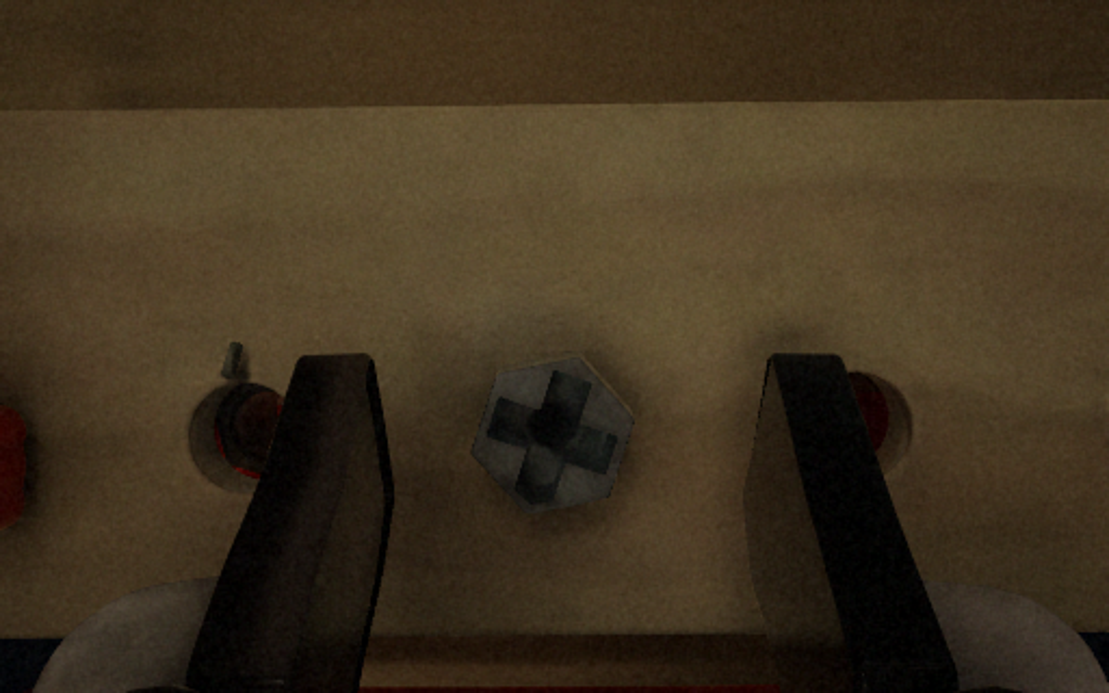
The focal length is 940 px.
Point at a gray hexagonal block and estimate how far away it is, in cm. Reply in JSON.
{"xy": [562, 416], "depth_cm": 12.0}
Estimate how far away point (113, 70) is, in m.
0.239
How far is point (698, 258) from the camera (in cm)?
12.2
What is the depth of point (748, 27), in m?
0.237
